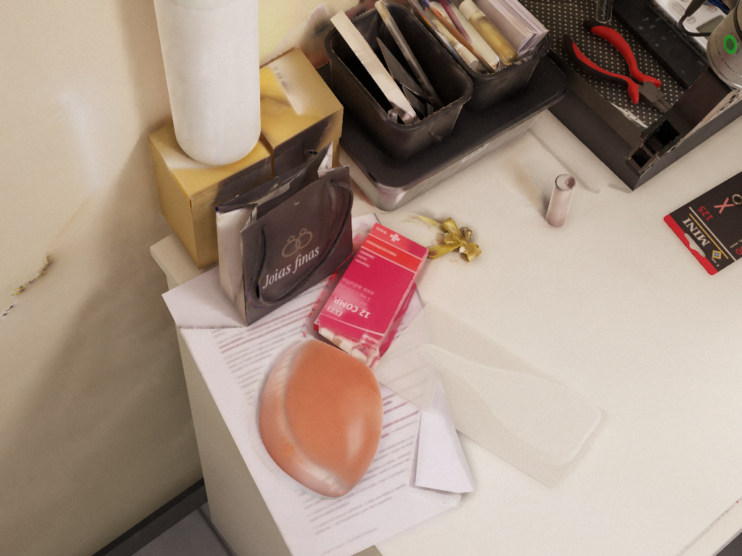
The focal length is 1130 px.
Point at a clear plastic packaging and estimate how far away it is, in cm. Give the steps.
Position in the image: (556, 423)
Opposite edges: (399, 336), (584, 452)
Size in pixels = √((584 − 399)² + (452 − 336)²) = 218 px
Actual size ≈ 19.2 cm
Depth = focal length × actual size / size in pixels = 1130 × 19.2 / 218 = 99.5 cm
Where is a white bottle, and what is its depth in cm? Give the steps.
Position in the image: (212, 37)
Opposite edges: (166, 82), (259, 81)
Size in pixels = √((259 − 166)² + (82 − 81)²) = 93 px
Actual size ≈ 7.2 cm
Depth = focal length × actual size / size in pixels = 1130 × 7.2 / 93 = 87.5 cm
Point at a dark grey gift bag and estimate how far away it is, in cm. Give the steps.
Position in the image: (309, 218)
Opposite edges: (219, 275), (351, 190)
Size in pixels = √((351 − 219)² + (275 − 190)²) = 157 px
Actual size ≈ 14.0 cm
Depth = focal length × actual size / size in pixels = 1130 × 14.0 / 157 = 100.8 cm
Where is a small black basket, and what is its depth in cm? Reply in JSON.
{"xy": [385, 130], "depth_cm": 98.5}
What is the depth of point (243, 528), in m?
1.626
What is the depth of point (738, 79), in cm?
78.0
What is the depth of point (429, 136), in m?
1.005
